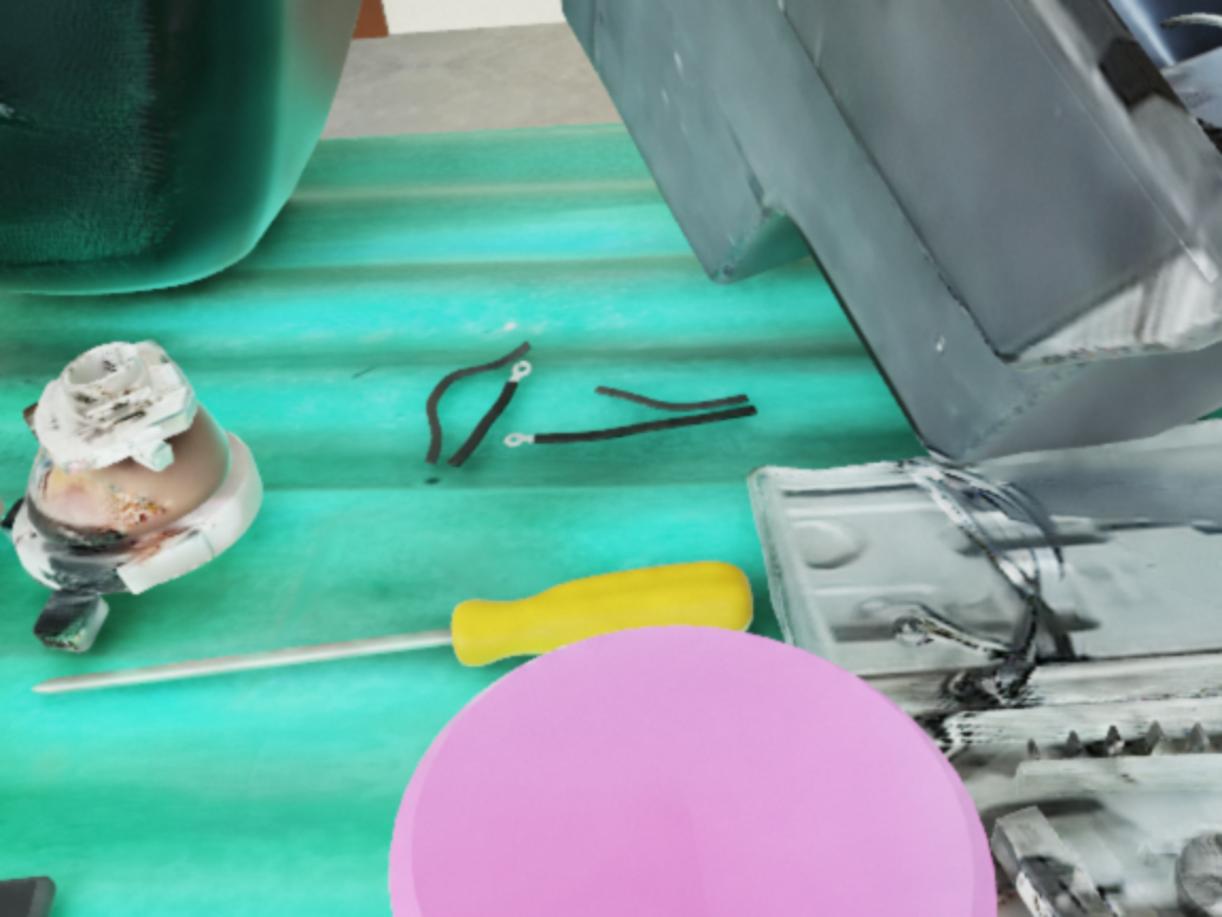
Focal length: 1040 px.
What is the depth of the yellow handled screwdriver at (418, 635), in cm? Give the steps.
True size ≈ 24.9 cm
Edges: (36, 685), (750, 592)
Size in pixels = √((750 - 36)² + (685 - 592)²) = 720 px
Depth = focal length · true size / size in pixels = 1040 · 24.9 / 720 = 36.0 cm
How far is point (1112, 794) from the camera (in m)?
0.29
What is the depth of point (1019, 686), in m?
0.31
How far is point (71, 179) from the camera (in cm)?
48.7
